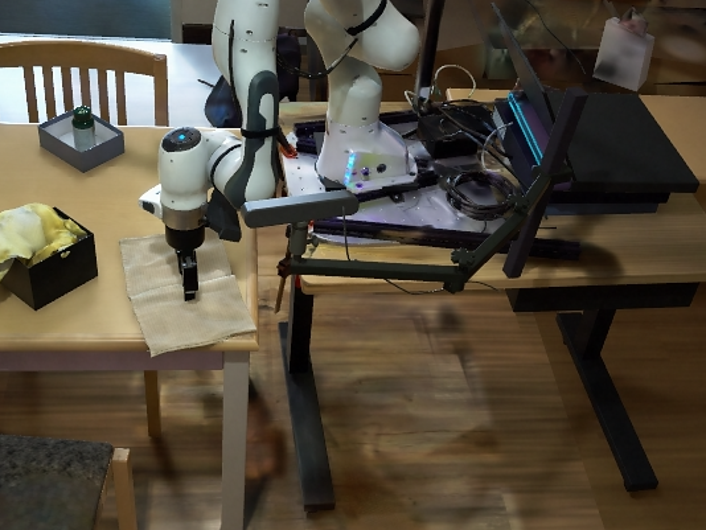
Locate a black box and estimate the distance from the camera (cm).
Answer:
[19, 280], 185.2 cm

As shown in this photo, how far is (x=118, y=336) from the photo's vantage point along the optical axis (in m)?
1.837

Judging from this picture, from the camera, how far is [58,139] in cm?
221.9

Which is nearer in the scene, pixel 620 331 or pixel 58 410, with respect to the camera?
pixel 58 410

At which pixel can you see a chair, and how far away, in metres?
(81,54), 2.478 metres

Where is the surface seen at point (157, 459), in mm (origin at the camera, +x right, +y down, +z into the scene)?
(-517, 515, 2581)

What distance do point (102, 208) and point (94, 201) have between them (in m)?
0.030

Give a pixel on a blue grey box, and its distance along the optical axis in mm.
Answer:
(48, 132), 2236 mm

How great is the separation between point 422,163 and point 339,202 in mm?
810

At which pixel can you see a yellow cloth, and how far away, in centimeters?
(15,237), 183.1 centimeters

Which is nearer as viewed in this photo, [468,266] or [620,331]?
[468,266]

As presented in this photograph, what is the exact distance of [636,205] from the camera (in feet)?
7.208

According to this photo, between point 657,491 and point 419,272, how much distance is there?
1.476m

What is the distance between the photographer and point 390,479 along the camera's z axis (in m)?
2.598

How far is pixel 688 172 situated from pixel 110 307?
125.4 centimetres

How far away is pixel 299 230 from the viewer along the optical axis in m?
1.460

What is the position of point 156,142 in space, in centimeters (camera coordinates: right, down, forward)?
(-47.0, -29.4, 234.7)

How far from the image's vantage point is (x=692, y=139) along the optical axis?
3226 millimetres

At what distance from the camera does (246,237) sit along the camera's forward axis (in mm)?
2099

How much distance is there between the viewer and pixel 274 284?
3157 mm

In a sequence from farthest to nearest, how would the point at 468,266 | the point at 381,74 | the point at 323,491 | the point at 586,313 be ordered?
the point at 381,74, the point at 586,313, the point at 323,491, the point at 468,266
